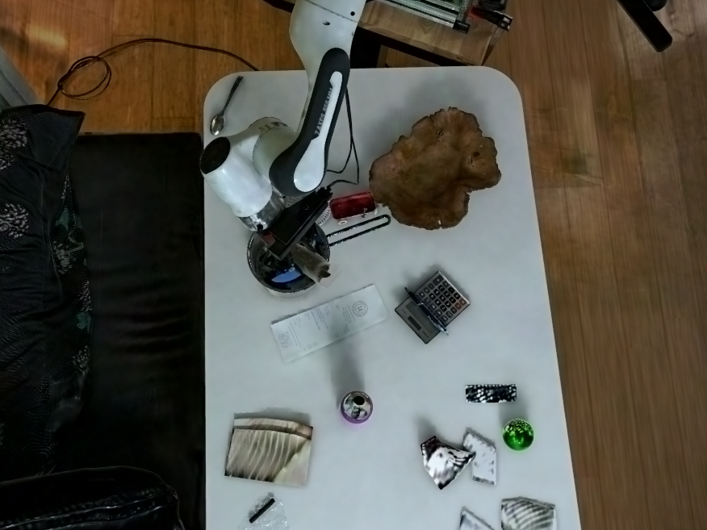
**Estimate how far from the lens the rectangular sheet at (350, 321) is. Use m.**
about 1.69m

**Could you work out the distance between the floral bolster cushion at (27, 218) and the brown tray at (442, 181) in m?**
about 0.95m

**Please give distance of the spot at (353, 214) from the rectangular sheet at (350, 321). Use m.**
about 0.24m

